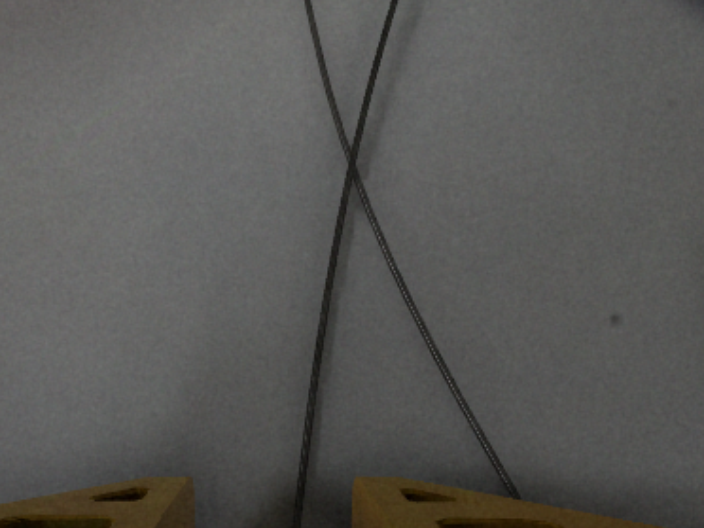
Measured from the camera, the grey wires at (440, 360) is 4 in away.
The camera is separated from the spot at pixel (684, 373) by 5 in.
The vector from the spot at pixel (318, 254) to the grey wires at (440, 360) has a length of 1 in.
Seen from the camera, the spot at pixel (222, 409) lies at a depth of 4 in.
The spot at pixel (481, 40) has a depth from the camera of 5 in.
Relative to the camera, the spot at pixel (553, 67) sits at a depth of 5 in.
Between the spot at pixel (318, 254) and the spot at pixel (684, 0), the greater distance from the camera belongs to the spot at pixel (684, 0).
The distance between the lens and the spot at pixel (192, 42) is 5 in.
